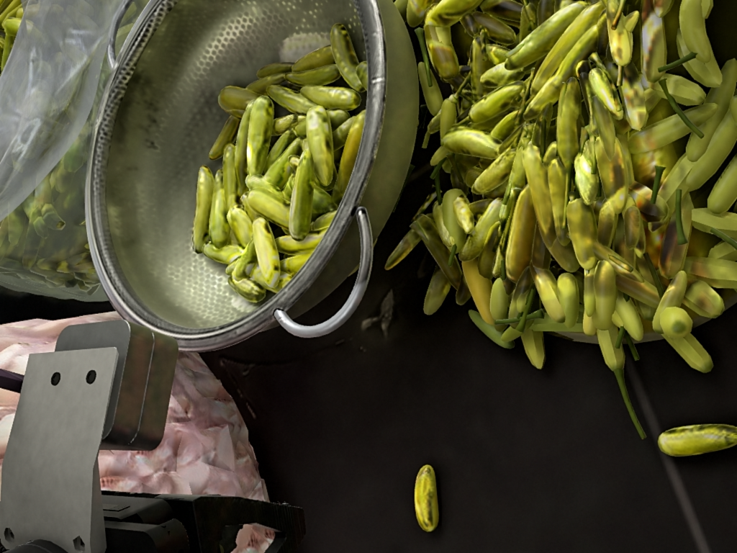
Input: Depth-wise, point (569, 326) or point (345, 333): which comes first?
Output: point (569, 326)
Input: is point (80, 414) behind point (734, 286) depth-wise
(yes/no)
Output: no
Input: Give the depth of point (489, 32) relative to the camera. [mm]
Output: 472 millimeters
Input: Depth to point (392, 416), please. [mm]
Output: 522 millimeters
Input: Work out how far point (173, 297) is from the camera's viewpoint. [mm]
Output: 593 millimeters
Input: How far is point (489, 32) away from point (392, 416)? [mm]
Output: 207 millimeters
